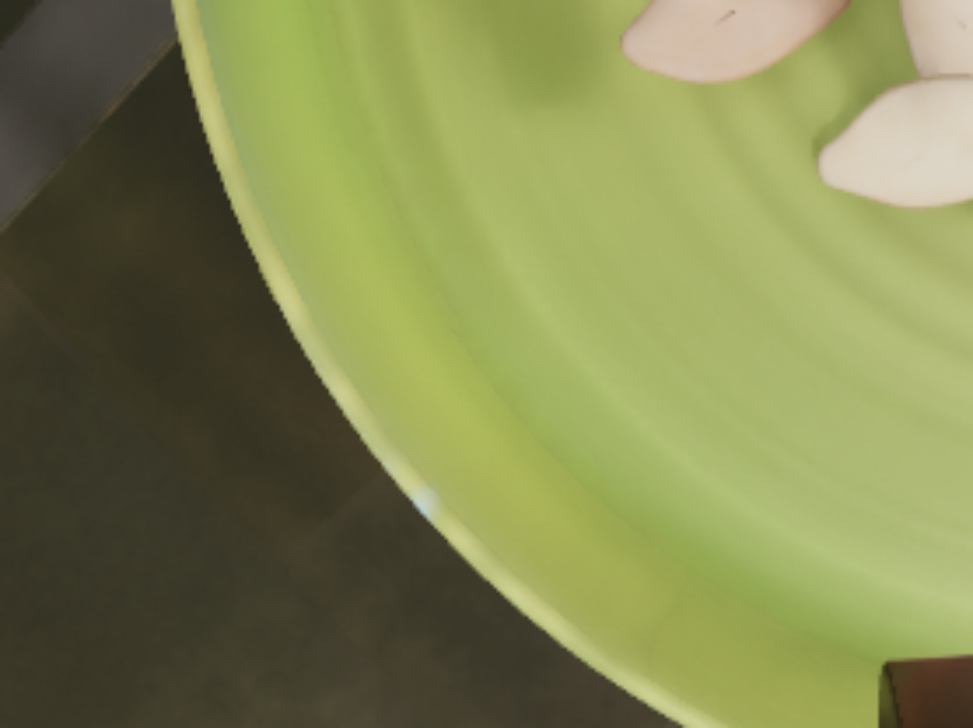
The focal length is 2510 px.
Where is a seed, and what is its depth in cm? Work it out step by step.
Location: (908, 138)
Opposite edges: (912, 80), (933, 205)
Span in the image = √((933 − 912)² + (205 − 80)²) = 127 px
Real span ≈ 1.2 cm
Distance = focal length × real span / span in the image = 2510 × 1.2 / 127 = 23.7 cm
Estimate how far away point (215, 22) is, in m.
0.215
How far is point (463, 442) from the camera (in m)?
0.229
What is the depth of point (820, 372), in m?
0.241
